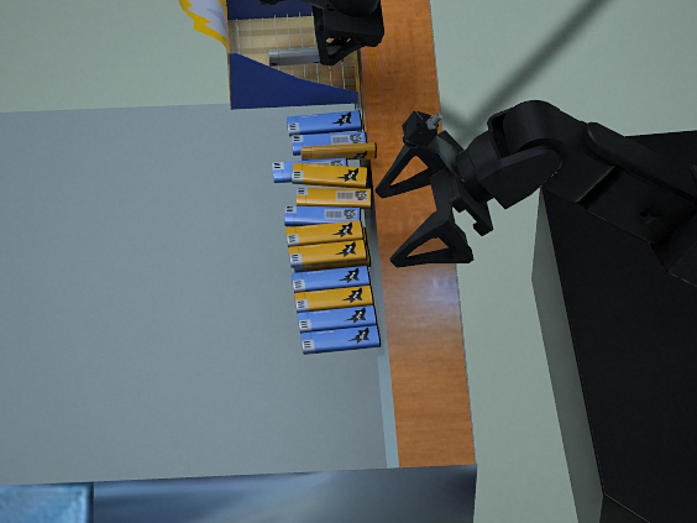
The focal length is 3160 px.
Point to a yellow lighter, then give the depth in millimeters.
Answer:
(315,199), 3354 millimeters

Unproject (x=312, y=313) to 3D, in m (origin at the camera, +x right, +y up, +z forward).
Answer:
(-0.038, -0.054, 3.262)

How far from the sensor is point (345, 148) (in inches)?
133.10

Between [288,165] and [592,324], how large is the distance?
2.147 feet

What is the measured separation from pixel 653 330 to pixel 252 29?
2.300 feet

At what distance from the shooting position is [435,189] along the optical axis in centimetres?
314.4

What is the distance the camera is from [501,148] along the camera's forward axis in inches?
123.67

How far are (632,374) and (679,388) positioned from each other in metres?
0.060

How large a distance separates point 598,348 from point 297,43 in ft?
2.052

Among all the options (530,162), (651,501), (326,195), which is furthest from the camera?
(651,501)

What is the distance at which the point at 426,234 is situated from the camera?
3124 mm

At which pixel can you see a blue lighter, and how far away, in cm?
(320, 283), 328.6 cm

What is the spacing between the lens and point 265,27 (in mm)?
3515

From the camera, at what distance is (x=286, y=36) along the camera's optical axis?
350.7 cm

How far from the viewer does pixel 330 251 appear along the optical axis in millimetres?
3297

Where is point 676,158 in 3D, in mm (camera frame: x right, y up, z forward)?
(421, 132, 4058)

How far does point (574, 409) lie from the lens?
12.850 ft

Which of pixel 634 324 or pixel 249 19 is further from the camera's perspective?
pixel 634 324
